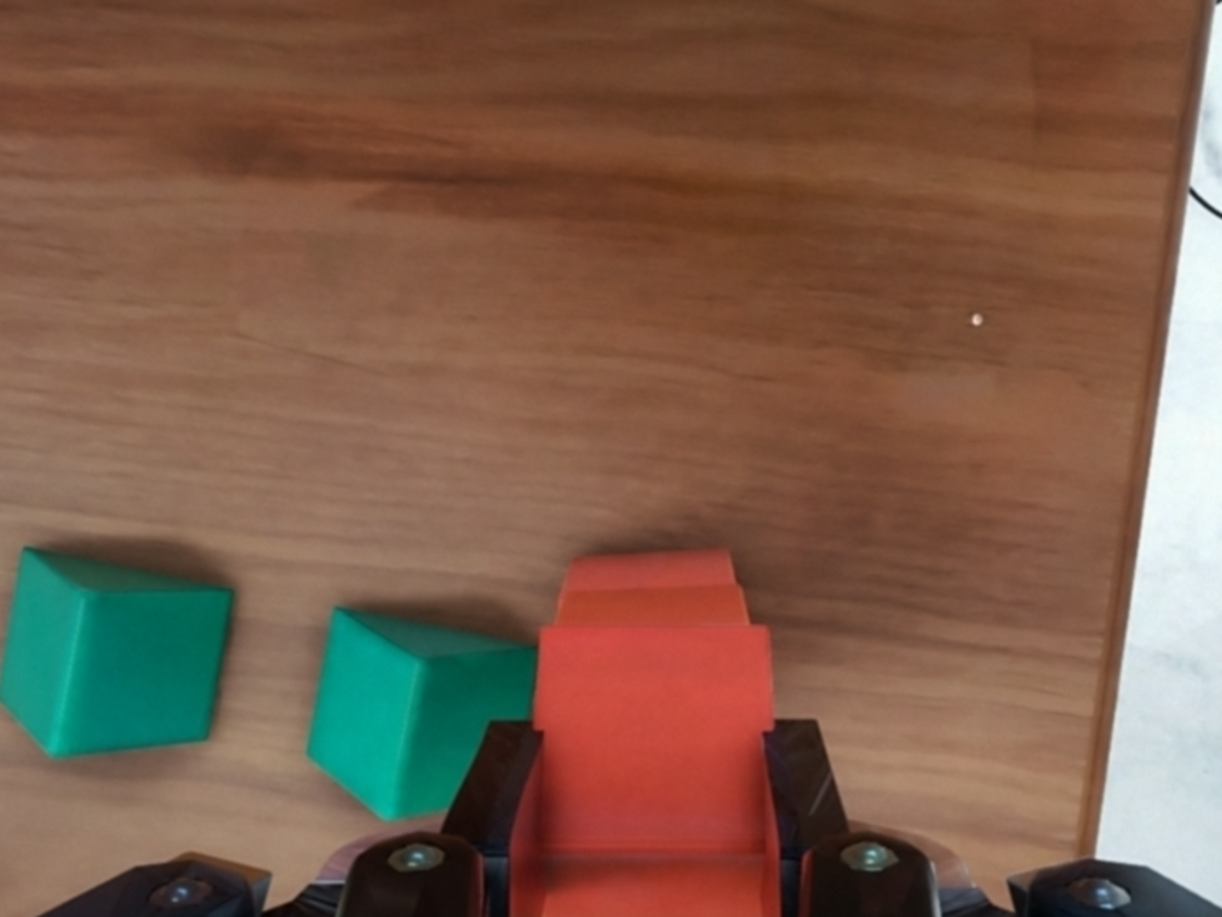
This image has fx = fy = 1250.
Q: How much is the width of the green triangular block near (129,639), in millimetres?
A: 39
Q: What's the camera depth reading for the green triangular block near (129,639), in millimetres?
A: 217
